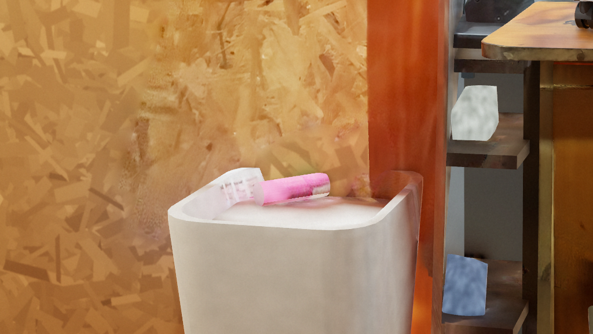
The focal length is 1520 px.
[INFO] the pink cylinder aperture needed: 3 centimetres.
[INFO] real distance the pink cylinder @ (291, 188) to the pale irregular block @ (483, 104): 39 centimetres.
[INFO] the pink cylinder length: 10 centimetres.
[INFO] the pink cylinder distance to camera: 197 centimetres.
